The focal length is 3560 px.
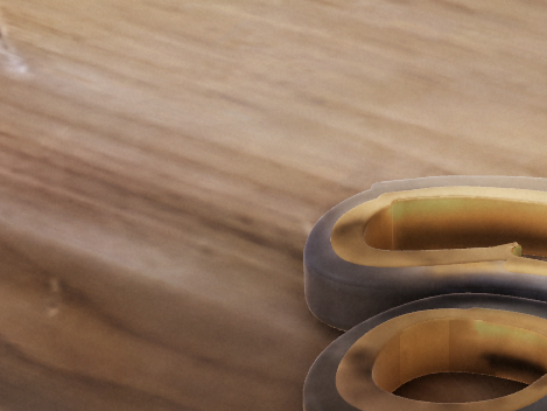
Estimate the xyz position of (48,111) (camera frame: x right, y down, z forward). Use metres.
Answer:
(-0.047, -0.020, 0.741)

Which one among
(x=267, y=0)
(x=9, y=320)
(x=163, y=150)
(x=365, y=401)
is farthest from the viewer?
(x=267, y=0)

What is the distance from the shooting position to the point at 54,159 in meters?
0.724

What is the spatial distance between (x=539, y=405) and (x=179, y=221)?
0.107 meters

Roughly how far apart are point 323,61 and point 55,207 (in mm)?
78

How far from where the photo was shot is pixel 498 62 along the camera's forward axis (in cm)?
75.3

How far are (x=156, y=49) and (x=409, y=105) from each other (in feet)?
0.195

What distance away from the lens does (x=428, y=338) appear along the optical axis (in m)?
0.650

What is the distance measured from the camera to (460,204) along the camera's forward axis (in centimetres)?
68.5

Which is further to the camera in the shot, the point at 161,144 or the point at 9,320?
the point at 161,144

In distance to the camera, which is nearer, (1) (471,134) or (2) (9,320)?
(2) (9,320)

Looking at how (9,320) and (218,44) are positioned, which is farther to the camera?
(218,44)

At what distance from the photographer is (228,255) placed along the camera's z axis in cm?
69.2

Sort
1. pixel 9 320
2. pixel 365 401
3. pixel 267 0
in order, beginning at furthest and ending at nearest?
pixel 267 0 > pixel 9 320 > pixel 365 401

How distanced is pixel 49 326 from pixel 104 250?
0.092ft

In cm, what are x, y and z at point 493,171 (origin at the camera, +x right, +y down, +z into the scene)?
(4.4, -0.7, 71.6)

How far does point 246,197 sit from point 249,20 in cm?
7.3

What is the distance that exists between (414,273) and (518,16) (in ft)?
0.407

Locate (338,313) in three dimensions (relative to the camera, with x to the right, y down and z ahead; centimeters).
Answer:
(1.2, 2.0, 66.5)

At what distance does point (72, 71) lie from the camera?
0.755 m

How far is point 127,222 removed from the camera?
27.67 inches

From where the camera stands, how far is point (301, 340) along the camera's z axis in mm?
666

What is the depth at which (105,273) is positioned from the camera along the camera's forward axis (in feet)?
2.255
